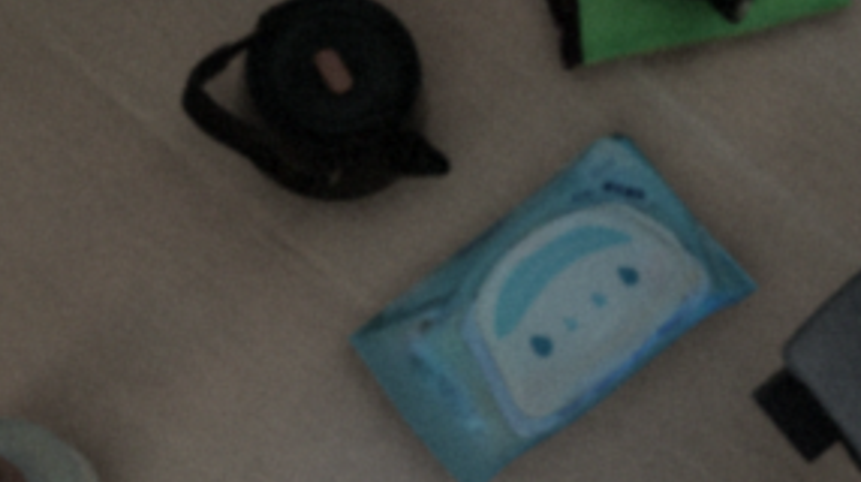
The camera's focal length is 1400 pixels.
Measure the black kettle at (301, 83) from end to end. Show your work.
Actual span ≈ 9.4 cm
Edge pixels: (279, 6), (335, 201)
Span in the image = √((335 − 279)² + (201 − 6)²) = 203 px
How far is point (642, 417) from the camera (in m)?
0.691
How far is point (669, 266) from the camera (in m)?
0.643
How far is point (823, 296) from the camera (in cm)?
72.2
